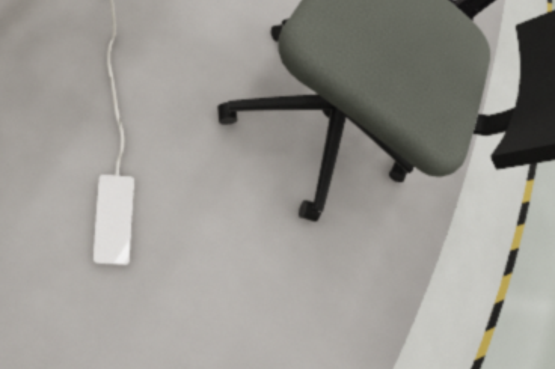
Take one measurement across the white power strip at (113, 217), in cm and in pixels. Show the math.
Physical size ≈ 22.9 cm
Opposite edges: (110, 263), (117, 170)
Size in the image = √((117 − 110)² + (263 − 170)²) = 93 px
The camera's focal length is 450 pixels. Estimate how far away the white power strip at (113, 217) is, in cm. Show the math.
Distance from the camera = focal length × physical size / size in the image = 450 × 22.9 / 93 = 110.8 cm
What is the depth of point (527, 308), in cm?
136.7
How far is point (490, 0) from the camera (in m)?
1.31
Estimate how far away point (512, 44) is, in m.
1.61
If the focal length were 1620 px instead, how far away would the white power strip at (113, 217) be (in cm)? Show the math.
Distance from the camera = focal length × physical size / size in the image = 1620 × 22.9 / 93 = 398.9 cm
